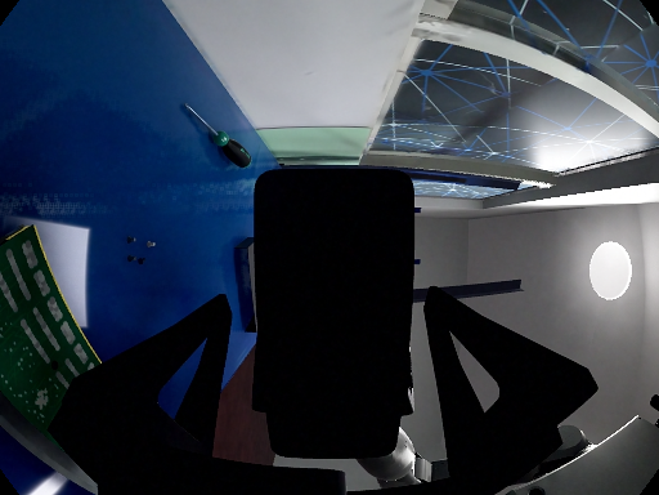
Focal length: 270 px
- 3cm of clearance, enough for the phone at [348, 219]?
a: Yes
b: No
- b: No
- What's the camera's distance to the green handled screwdriver at [234, 151]?
a: 45.3cm
b: 22.1cm
c: 31.6cm
d: 15.5cm
- c: 31.6cm
